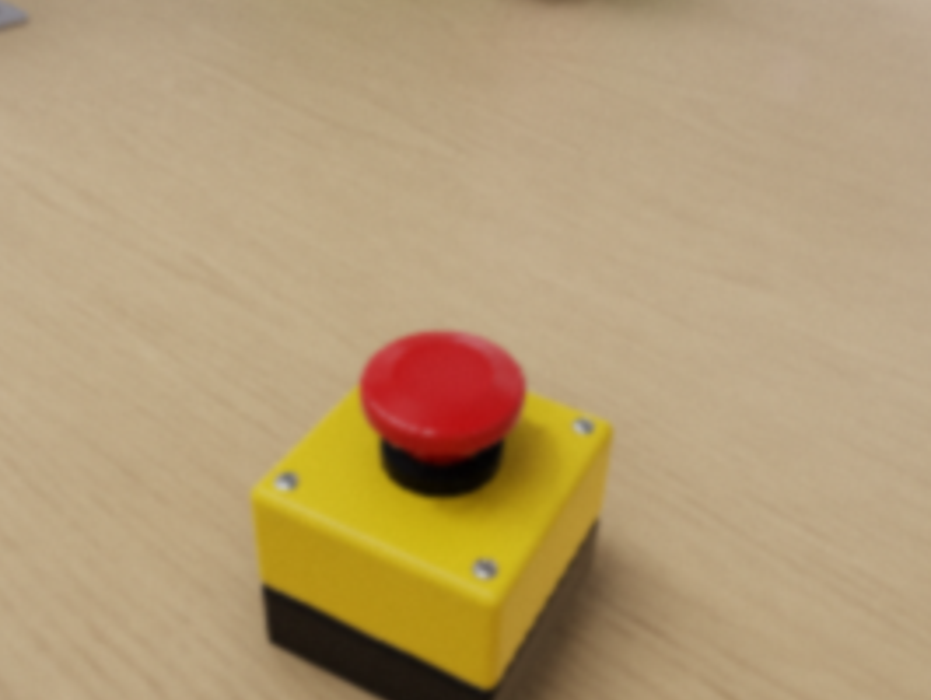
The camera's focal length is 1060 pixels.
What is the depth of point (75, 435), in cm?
34.3
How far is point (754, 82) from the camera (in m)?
0.62
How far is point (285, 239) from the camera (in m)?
0.45
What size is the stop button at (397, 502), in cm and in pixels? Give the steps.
Actual size ≈ 8.5 cm
Opposite edges: (297, 444), (570, 601)
Size in pixels = √((570 − 297)² + (601 − 444)²) = 315 px
